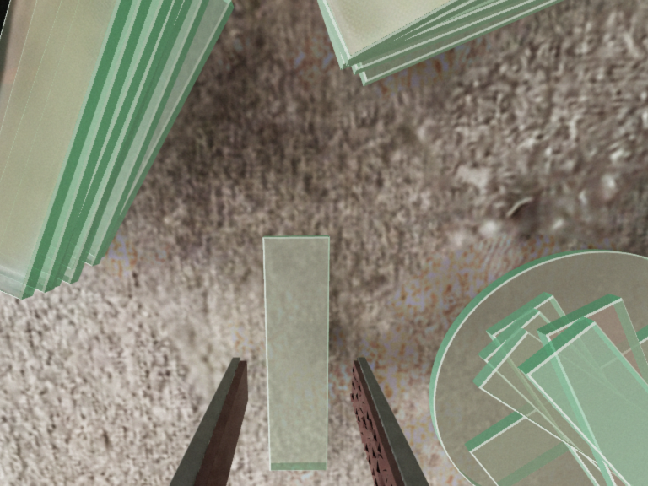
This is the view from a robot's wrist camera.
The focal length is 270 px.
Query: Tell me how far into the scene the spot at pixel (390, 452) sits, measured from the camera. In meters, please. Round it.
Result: 0.08 meters
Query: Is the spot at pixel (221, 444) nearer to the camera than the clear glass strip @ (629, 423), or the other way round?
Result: The spot at pixel (221, 444)
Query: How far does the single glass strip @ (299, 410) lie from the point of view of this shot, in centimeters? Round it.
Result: 13 centimeters
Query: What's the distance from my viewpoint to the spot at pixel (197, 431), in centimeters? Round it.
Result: 8 centimeters
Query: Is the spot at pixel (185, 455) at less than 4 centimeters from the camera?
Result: No
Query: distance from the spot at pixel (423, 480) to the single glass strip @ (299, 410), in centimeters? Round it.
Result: 8 centimeters
